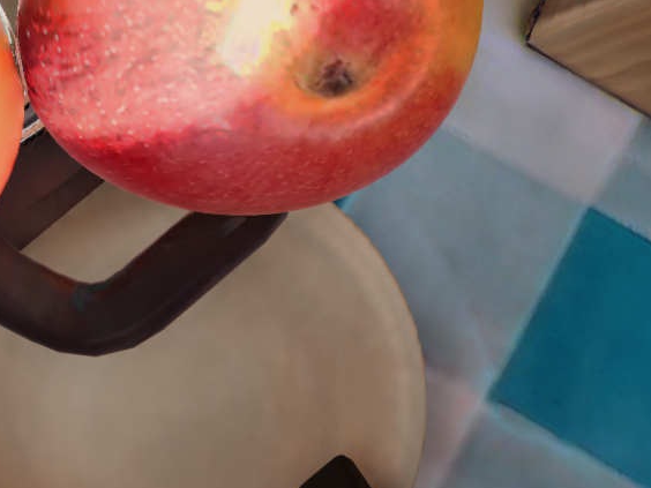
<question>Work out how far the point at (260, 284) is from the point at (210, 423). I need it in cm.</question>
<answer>Around 3.6 cm.</answer>
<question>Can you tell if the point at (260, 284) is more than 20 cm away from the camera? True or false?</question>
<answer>True.</answer>
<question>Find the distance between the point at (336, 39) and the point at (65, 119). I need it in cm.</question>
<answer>Around 5.1 cm.</answer>
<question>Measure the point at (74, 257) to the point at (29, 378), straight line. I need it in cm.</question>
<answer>Around 3.1 cm.</answer>
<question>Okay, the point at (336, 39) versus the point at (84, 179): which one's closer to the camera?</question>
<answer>The point at (336, 39).</answer>
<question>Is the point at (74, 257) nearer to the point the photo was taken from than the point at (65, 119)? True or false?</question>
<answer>False.</answer>
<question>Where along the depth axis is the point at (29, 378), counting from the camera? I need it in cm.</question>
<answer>Around 40.3 cm.</answer>
